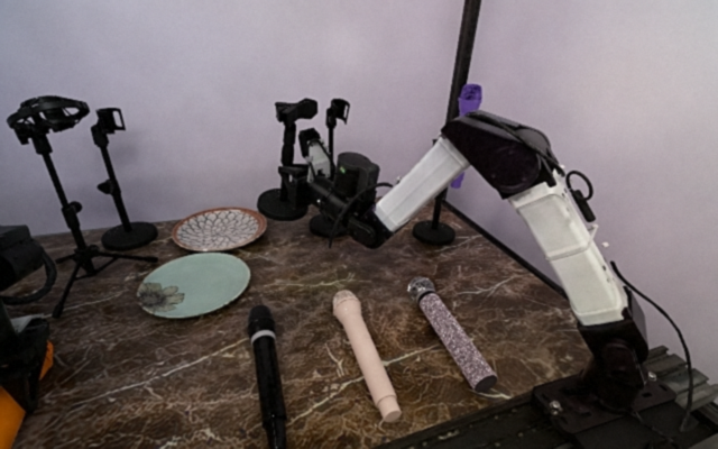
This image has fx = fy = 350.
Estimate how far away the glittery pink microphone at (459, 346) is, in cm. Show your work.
Real size ~ 22.2 cm
Edges: (413, 279), (489, 389)
Size in the image = sqrt((489 - 413)**2 + (389 - 279)**2) = 134 px
Distance from the camera = focal length * real size / size in the image = 350 * 22.2 / 134 = 58.0 cm
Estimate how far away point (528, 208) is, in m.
0.439
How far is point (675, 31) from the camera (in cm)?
54.2
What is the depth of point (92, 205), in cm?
88.0
